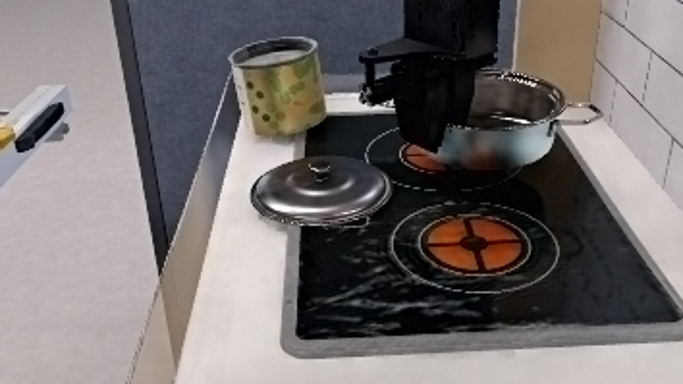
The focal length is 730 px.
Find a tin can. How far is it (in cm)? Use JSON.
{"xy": [271, 107], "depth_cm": 53.0}
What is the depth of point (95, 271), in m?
1.616
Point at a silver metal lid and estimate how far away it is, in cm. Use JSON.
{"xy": [309, 192], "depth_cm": 44.3}
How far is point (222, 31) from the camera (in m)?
0.742
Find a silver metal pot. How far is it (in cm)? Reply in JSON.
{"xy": [510, 107], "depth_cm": 49.3}
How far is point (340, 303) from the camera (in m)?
0.360
